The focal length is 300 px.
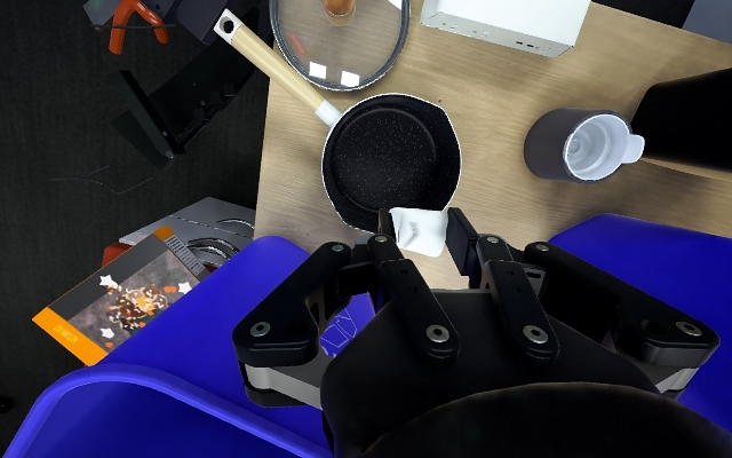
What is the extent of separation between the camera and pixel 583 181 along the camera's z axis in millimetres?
370

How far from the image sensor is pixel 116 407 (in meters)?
0.281

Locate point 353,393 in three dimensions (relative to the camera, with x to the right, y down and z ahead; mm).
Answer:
(-3, 38, 69)

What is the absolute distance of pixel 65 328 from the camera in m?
0.656

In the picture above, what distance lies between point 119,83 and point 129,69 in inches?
32.28

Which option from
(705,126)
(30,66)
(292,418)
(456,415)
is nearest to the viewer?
(456,415)

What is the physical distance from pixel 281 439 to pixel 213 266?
621 mm

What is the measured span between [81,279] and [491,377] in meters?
1.707

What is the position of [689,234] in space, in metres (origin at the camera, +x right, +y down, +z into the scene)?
(0.369, 0.006, 0.342)

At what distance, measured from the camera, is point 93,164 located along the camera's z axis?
1109mm

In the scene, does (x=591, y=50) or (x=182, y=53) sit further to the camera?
(x=182, y=53)

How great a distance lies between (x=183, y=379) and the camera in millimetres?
173

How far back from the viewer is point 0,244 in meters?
1.191

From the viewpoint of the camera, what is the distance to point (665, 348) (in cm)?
8.0

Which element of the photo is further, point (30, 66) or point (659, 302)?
point (30, 66)

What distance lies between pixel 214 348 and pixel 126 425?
0.597 feet

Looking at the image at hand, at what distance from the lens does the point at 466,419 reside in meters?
0.042

